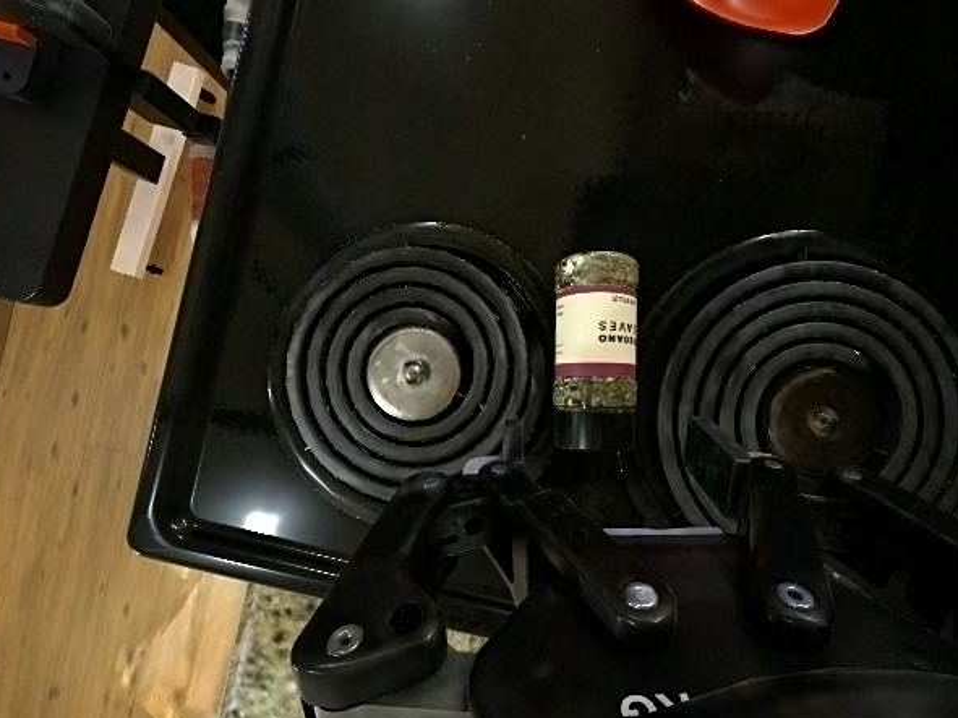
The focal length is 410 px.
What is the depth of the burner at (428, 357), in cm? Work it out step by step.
Physical span: about 14.4 cm
Opposite edges: (293, 414), (524, 317)
Apparent span = sqrt((524 - 293)^2 + (414 - 317)^2) = 251 px
Distance = focal length * physical span / apparent span = 410 * 14.4 / 251 = 23.5 cm
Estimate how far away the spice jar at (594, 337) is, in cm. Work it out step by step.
Physical span: about 8.1 cm
Opposite edges: (594, 412), (596, 251)
Apparent span = sqrt((596 - 594)^2 + (412 - 251)^2) = 161 px
Distance = focal length * physical span / apparent span = 410 * 8.1 / 161 = 20.6 cm
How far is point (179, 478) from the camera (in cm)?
24.8
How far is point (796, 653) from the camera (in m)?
0.066
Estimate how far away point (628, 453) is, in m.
0.246
